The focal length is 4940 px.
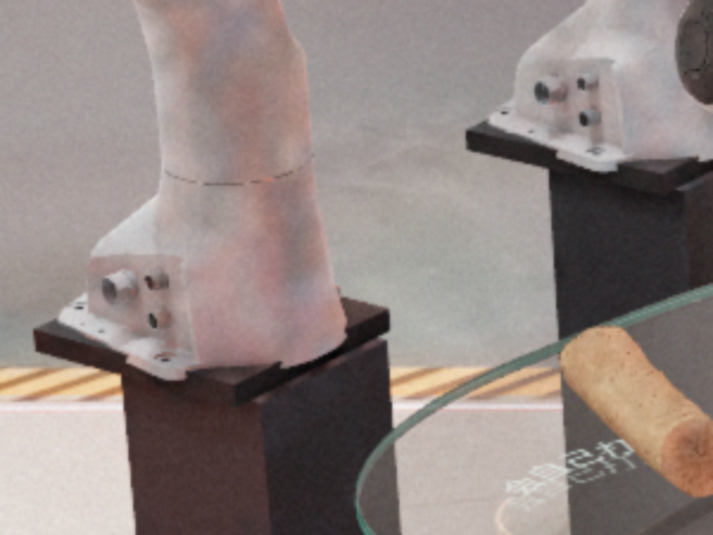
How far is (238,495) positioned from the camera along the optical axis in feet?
11.82

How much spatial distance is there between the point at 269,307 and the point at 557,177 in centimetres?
48.0

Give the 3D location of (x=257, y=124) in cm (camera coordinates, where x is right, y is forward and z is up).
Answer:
(-7.0, 352.9, 10.2)

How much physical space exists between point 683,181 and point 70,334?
54.6 centimetres

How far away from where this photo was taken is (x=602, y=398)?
3408 millimetres

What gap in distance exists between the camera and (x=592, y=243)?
156.79 inches

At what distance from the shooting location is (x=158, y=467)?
3652 millimetres

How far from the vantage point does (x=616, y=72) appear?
390.1 centimetres

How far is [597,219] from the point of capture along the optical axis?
3.97m

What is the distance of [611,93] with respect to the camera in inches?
154.28

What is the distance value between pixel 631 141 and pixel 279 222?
453 millimetres

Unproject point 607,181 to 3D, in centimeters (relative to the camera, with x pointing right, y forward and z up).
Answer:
(19.9, 392.9, 6.8)

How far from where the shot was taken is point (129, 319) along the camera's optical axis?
11.946ft

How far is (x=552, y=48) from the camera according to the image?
3.97 metres

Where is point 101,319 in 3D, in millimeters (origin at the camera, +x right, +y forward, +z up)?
(-189, 3669, -39)

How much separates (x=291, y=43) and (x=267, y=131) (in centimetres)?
6.5
